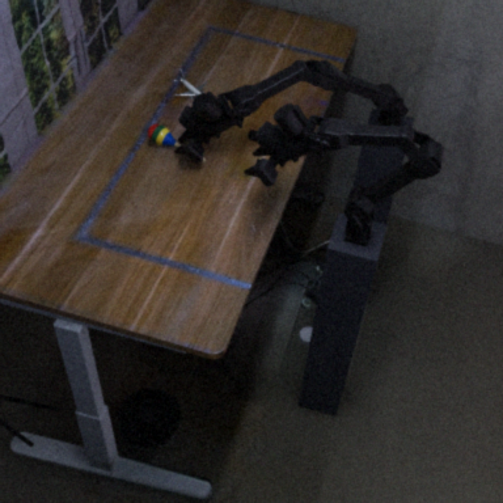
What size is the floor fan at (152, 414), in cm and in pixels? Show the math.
Real span ≈ 20.8 cm
Opposite edges: (127, 440), (172, 395)
Span in pixels = √((172 − 127)² + (440 − 395)²) = 64 px
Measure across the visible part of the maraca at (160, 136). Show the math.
Real span ≈ 7.4 cm
Opposite edges: (150, 126), (169, 145)
Span in pixels = √((169 − 150)² + (145 − 126)²) = 27 px
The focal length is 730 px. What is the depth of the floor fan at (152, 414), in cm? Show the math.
Distance = focal length × real span ÷ span in pixels = 730 × 20.8 ÷ 64 = 237.2 cm
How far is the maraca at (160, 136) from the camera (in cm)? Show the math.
Distance = focal length × real span ÷ span in pixels = 730 × 7.4 ÷ 27 = 200.1 cm
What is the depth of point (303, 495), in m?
2.404
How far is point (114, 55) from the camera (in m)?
2.386
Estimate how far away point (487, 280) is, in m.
3.118
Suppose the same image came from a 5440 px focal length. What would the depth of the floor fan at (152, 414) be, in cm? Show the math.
Distance = focal length × real span ÷ span in pixels = 5440 × 20.8 ÷ 64 = 1768.0 cm
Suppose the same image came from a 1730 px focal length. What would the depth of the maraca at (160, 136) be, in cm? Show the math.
Distance = focal length × real span ÷ span in pixels = 1730 × 7.4 ÷ 27 = 474.1 cm
